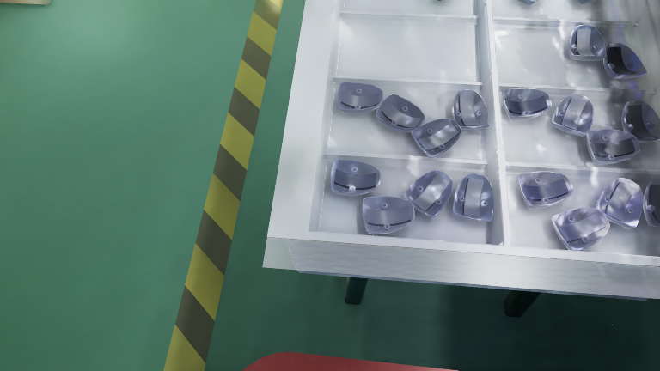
- Can you tell me whether the plastic shell at (601, 142) or point (408, 35) is closer to the camera?
1) point (408, 35)
2) the plastic shell at (601, 142)
- 2) the plastic shell at (601, 142)
- Can you tell me whether point (537, 184) or point (597, 37) is closer to the camera?
1) point (597, 37)
2) point (537, 184)
- 2) point (537, 184)
- Along the viewing direction, how far away is point (399, 163)?
1) 454 mm
2) 996 mm
- 1) 454 mm
- Quick one: depth of point (630, 246)?
1) 252 mm
2) 154 mm
3) 95 mm
4) 412 mm
- 4) 412 mm
- Distance between point (590, 65) and point (408, 35) please
1) 62 mm
2) 109 mm
3) 191 mm
- 3) 191 mm
